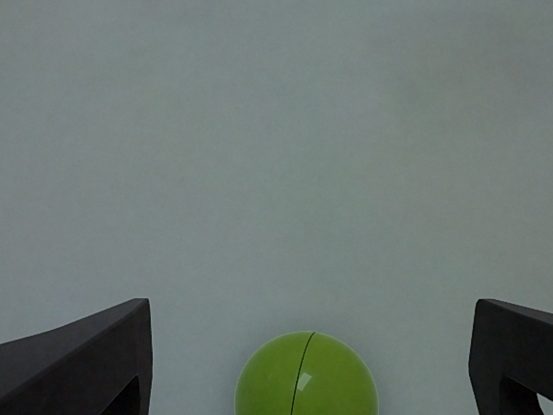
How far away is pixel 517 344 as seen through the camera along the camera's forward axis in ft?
0.345

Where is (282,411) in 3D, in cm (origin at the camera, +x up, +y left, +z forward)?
(-4.5, -0.1, 16.4)

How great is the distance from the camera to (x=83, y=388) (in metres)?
0.079

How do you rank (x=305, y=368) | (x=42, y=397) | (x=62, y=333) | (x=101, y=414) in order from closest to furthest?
1. (x=42, y=397)
2. (x=62, y=333)
3. (x=101, y=414)
4. (x=305, y=368)

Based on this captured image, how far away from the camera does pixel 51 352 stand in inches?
2.94

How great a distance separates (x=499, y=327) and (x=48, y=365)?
0.070 metres

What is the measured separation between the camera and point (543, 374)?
0.320ft

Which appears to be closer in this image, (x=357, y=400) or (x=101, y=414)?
(x=101, y=414)

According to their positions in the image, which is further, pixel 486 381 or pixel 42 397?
pixel 486 381

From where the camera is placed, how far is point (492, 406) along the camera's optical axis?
0.116 meters

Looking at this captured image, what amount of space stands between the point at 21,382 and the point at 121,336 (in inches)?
1.38

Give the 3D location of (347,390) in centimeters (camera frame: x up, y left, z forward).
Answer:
(-4.1, -1.6, 16.7)

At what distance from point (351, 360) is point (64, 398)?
109mm

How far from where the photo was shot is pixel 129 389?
0.111 metres

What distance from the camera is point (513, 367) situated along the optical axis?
0.107m

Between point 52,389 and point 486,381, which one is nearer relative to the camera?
point 52,389

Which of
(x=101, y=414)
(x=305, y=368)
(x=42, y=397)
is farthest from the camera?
(x=305, y=368)

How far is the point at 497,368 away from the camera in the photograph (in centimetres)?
11.3

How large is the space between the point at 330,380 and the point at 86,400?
93mm

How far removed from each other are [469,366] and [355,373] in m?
0.047

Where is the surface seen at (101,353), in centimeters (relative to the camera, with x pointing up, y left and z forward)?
(-1.7, 2.1, 8.6)

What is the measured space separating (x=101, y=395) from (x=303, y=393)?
84 millimetres

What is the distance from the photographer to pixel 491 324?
0.116m
